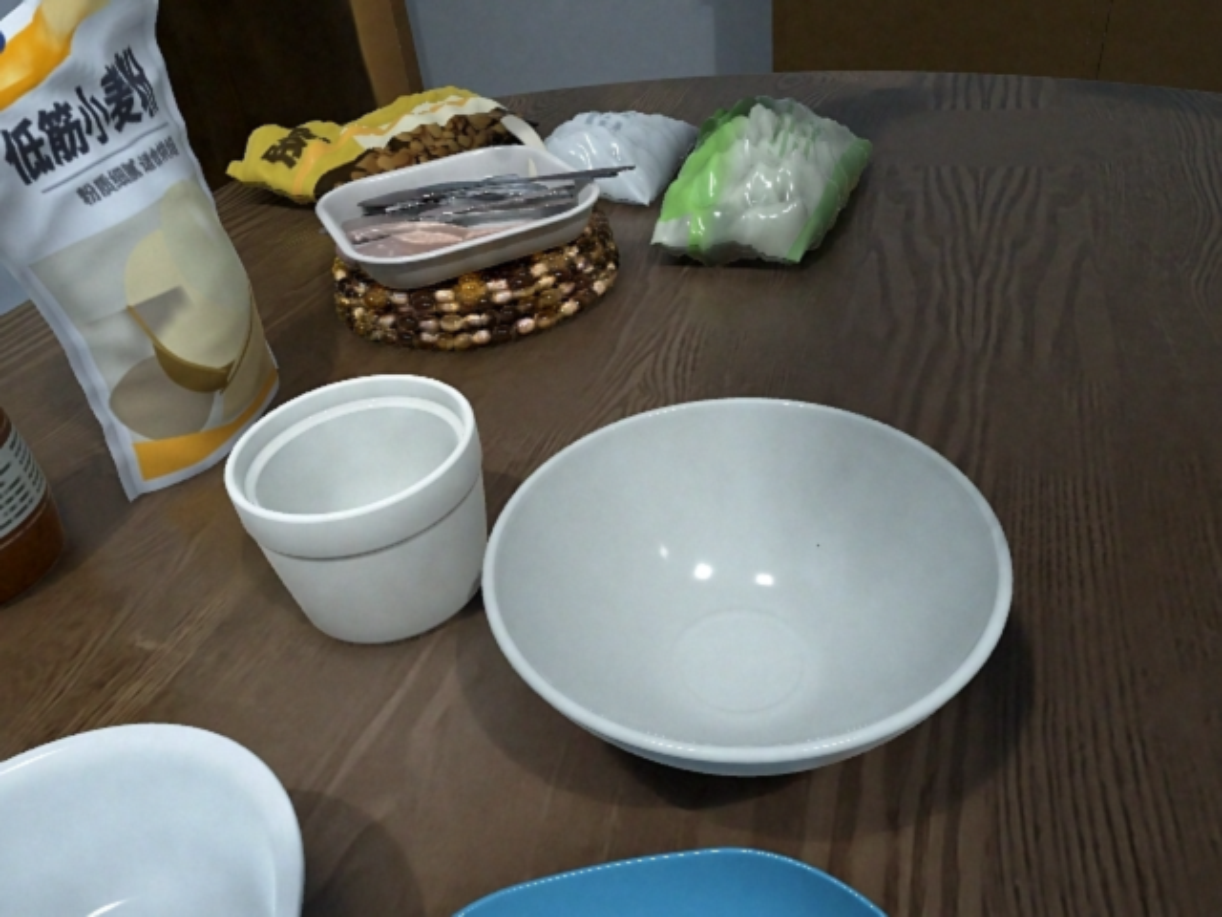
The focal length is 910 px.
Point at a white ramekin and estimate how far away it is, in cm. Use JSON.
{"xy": [386, 493], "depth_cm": 36.7}
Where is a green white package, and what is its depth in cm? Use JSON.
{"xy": [778, 157], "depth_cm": 53.6}
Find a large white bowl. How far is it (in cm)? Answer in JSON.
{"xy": [781, 633], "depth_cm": 29.5}
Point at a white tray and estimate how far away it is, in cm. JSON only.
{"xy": [533, 201], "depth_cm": 54.3}
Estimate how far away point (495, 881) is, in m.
0.247
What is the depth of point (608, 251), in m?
0.530
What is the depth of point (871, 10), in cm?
167.5
